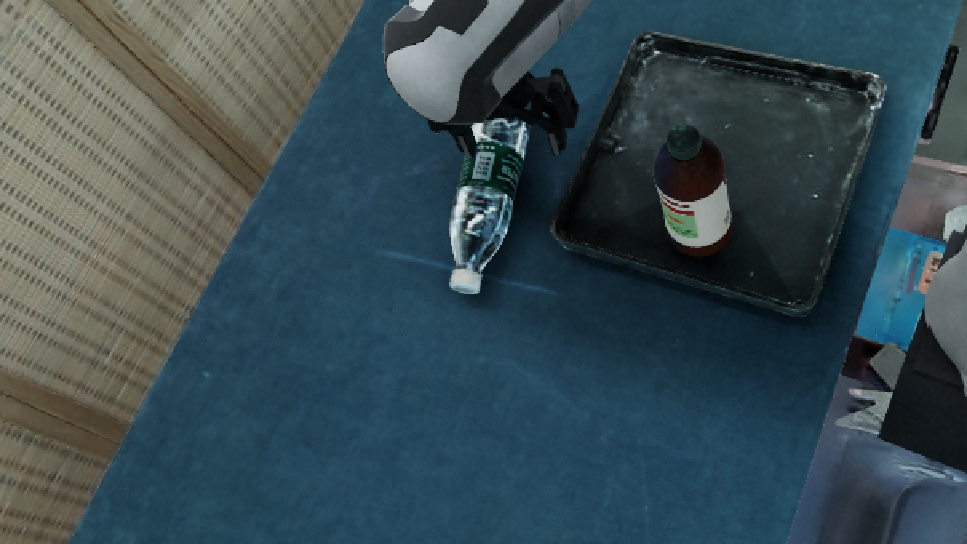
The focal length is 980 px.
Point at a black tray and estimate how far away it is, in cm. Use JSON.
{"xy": [815, 154], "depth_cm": 103.3}
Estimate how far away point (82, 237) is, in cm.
140.9
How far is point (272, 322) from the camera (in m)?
1.129
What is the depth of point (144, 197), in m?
1.496
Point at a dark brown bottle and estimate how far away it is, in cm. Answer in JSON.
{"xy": [694, 234], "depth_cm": 97.1}
